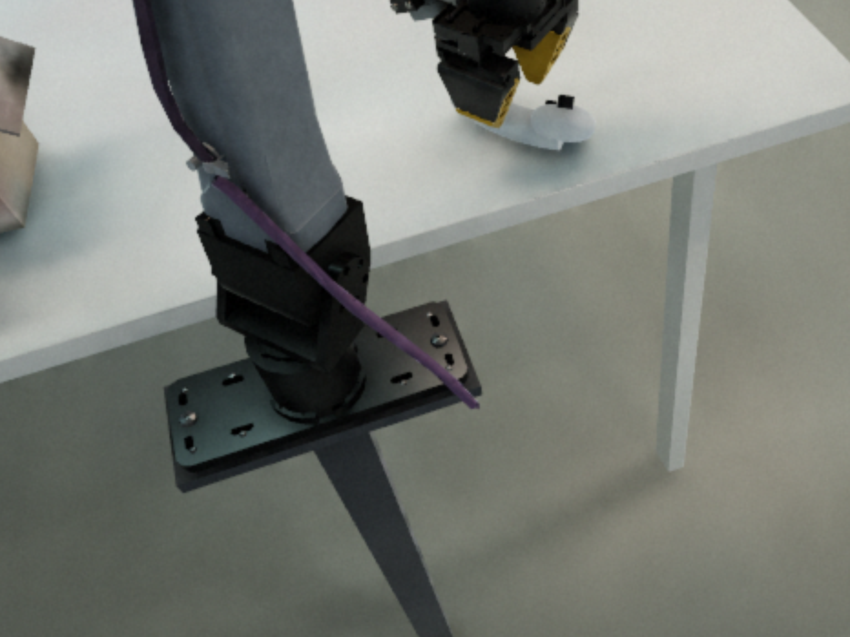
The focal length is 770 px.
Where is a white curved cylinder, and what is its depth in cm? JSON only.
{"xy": [570, 121], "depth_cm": 61.9}
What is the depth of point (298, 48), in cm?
35.3
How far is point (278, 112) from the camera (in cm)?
35.6
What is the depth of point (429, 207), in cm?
63.4
